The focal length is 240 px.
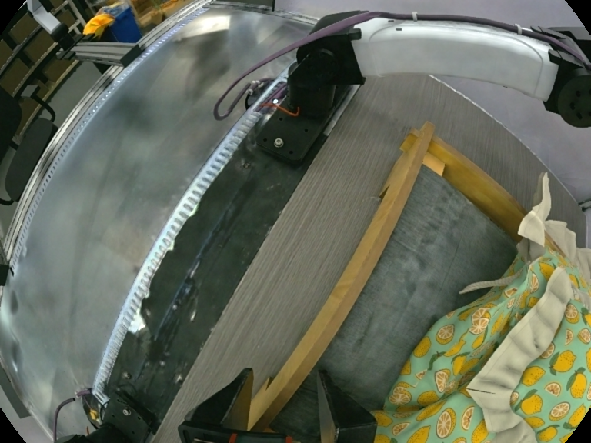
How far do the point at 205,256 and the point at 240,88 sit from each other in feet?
0.91

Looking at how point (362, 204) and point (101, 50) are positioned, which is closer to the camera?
point (362, 204)

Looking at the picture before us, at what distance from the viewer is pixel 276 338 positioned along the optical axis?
0.26 meters

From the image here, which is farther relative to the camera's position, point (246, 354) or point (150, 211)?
point (150, 211)

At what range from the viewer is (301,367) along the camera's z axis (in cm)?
15.3

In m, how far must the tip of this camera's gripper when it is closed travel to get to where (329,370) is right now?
0.04

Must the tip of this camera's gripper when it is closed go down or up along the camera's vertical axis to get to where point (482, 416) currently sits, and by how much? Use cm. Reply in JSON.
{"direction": "down", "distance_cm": 4.1}

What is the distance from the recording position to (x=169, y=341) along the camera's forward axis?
253 millimetres

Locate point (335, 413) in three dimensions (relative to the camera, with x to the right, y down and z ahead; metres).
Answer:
(0.023, 0.109, 0.105)

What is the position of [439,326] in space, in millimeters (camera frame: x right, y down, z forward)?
(125, 91, 170)

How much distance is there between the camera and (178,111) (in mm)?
342

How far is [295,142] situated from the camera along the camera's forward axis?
30.1cm

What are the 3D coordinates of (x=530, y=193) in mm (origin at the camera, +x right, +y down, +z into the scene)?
(466, -56, 312)

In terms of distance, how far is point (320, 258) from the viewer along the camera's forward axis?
0.28 metres

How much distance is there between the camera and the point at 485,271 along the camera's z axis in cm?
21.1

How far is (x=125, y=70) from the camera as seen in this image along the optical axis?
387mm

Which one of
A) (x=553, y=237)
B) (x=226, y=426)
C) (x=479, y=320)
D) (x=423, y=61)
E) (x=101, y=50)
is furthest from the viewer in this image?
(x=101, y=50)

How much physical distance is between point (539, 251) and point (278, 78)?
41.8cm

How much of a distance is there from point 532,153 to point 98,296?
87.3 centimetres

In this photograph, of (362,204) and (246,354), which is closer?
(246,354)

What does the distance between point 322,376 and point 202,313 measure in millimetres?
174

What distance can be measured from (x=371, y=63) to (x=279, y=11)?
1.508ft

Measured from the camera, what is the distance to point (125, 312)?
26.3cm

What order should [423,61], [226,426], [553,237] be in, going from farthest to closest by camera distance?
[553,237] > [423,61] > [226,426]

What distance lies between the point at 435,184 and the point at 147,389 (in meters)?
0.45

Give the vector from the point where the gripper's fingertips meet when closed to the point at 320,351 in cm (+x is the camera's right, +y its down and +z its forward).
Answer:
(2.6, -3.8, -0.9)

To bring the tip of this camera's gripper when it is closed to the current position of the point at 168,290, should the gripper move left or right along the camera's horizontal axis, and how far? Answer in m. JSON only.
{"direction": "left", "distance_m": 0.154}
